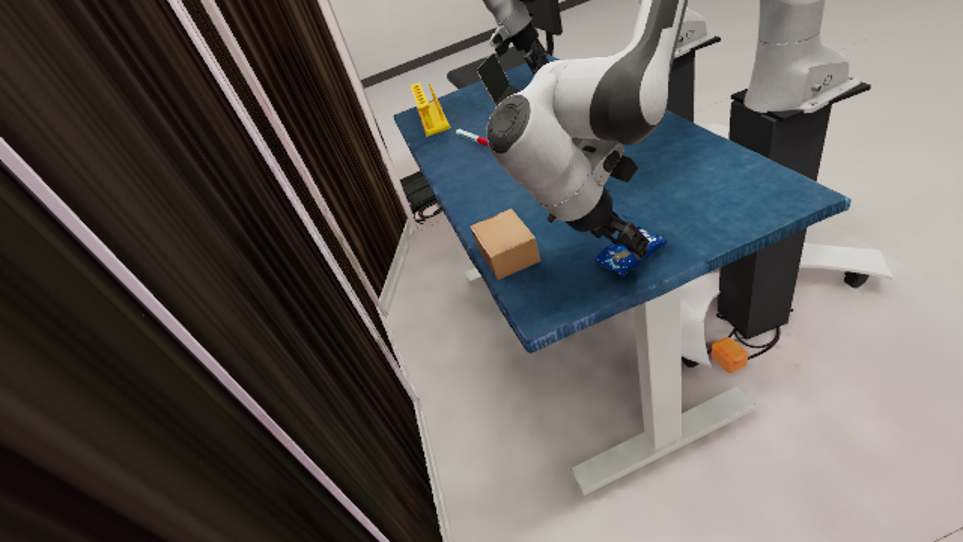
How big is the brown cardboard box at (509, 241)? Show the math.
Physical span ≈ 10.5 cm
Edge pixels: (481, 254), (531, 232)
Span in the image = √((531 - 481)² + (254 - 232)²) = 55 px
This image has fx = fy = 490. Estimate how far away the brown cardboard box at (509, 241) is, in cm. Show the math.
Distance = focal length · physical span / span in the image = 490 · 10.5 / 55 = 93.5 cm
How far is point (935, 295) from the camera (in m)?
1.429
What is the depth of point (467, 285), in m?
2.021
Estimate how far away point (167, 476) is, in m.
0.274
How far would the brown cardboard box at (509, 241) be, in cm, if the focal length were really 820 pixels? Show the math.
Distance = focal length · physical span / span in the image = 820 · 10.5 / 55 = 156.5 cm
